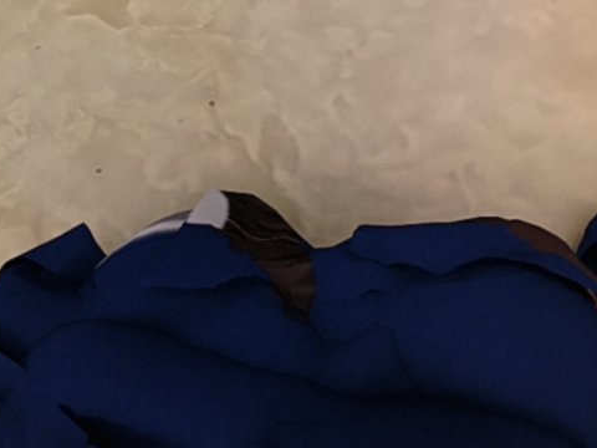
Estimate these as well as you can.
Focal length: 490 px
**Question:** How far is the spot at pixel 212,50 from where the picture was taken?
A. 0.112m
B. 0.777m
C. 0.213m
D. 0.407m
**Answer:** C.

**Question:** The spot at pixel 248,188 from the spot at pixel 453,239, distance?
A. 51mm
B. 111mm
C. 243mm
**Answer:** B.

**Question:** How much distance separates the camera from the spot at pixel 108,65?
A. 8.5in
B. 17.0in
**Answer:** A.

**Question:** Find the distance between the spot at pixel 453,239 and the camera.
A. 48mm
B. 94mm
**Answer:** B.

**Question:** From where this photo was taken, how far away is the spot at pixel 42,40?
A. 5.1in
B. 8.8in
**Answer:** B.

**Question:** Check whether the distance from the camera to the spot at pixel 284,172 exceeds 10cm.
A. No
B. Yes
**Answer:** B.

